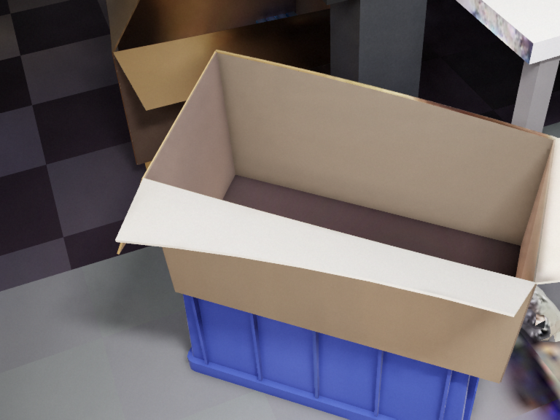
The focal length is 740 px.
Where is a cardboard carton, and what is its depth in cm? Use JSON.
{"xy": [289, 163], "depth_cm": 148.3}
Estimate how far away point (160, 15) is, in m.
2.057
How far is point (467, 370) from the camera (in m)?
1.200
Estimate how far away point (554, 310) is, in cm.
153.1
